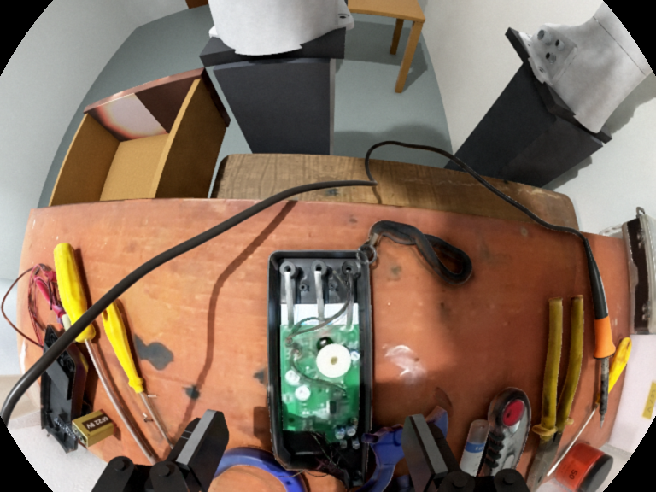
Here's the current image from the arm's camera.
In this picture, how far from the camera is the large yellow screwdriver at (71, 303) in millimetres? -> 147
Where along the depth axis is the yellow handled pliers at (549, 423), counting from the camera in millimetres? -> 128
At what distance from the camera does the power cord at (202, 237) appear in millimetres? -> 133
Tell me which of the tube at (477, 438) and point (526, 156) sits nearer to the lens. -> tube at (477, 438)
